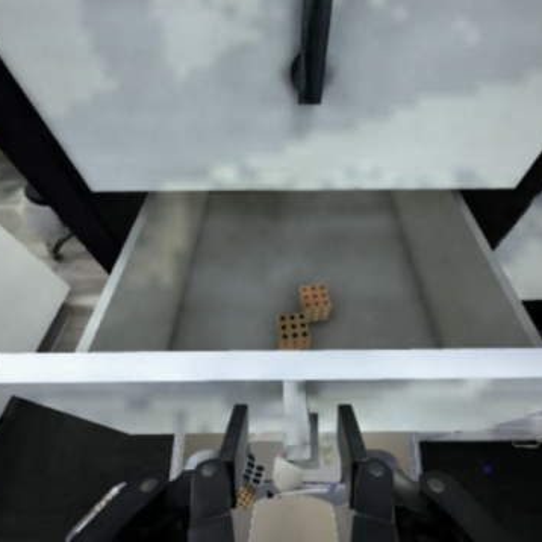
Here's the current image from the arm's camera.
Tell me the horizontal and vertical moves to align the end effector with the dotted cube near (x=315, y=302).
Right by 23 mm, then up by 23 mm
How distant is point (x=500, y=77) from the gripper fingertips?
Around 221 mm
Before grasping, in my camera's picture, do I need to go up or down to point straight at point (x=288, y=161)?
Up
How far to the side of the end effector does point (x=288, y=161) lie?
Left by 3 mm
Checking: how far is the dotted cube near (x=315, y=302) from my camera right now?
Around 298 mm
